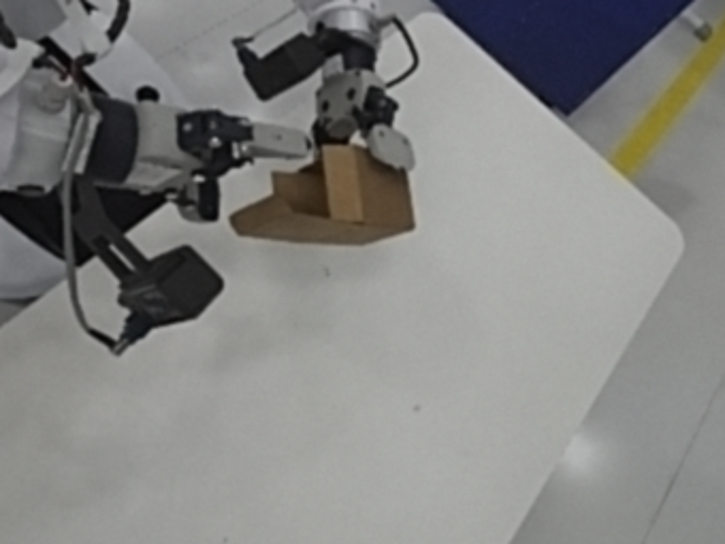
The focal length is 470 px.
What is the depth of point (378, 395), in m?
0.583
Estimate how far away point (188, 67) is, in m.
1.480
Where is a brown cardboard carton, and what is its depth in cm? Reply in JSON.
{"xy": [357, 188], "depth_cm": 41.6}
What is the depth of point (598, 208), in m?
0.758
